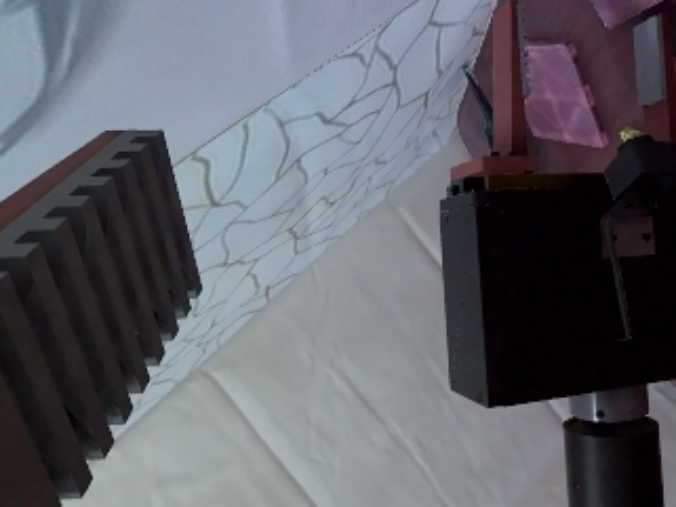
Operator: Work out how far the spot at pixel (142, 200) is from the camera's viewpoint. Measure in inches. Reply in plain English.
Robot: The spot at pixel (142, 200) lies at roughly 3 in from the camera.
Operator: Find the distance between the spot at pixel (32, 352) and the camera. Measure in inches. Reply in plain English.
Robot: The image puts the spot at pixel (32, 352) at a depth of 2 in.
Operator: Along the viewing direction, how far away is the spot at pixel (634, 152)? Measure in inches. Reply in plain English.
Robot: The z-distance from the camera to the spot at pixel (634, 152) is 10 in.
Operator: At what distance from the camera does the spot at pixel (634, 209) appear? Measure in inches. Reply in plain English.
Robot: The range from the camera to the spot at pixel (634, 209) is 10 in.
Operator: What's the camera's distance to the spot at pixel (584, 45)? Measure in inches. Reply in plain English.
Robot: Seen from the camera, the spot at pixel (584, 45) lies at a depth of 15 in.
